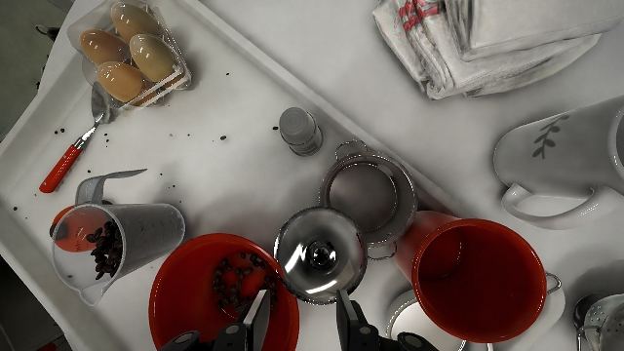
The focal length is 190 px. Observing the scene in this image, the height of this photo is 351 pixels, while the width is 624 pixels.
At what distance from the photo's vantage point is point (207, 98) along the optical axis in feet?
0.86

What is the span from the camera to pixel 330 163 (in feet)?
0.78

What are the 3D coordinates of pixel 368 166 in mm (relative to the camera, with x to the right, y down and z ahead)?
(69, -11, 230)

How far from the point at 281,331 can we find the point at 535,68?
1.293ft

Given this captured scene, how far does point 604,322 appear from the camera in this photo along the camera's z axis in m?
0.17

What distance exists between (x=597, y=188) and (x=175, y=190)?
0.42 metres

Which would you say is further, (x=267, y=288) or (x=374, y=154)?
(x=267, y=288)

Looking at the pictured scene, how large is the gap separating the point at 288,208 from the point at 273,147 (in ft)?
0.27

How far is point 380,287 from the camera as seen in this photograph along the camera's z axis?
22.4cm

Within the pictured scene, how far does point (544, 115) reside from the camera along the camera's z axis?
21.4 cm

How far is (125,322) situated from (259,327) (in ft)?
1.02

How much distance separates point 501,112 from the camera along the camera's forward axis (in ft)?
0.72

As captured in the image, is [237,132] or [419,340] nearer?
[419,340]

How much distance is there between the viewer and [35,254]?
276 mm

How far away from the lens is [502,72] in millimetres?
183

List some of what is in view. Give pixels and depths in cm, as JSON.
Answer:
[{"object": "small steel pot", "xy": [398, 206], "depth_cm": 22.1}, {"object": "folded white towels", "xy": [409, 29], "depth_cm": 20.0}, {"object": "white mug", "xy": [557, 148], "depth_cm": 15.3}, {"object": "red mug", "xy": [502, 273], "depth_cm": 16.1}, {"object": "clear container", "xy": [155, 229], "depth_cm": 20.8}, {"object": "egg carton", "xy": [113, 71], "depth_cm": 20.0}]

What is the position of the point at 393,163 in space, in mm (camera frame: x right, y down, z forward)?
(83, -12, 190)

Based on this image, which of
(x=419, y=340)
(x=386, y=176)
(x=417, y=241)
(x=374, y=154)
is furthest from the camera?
(x=386, y=176)
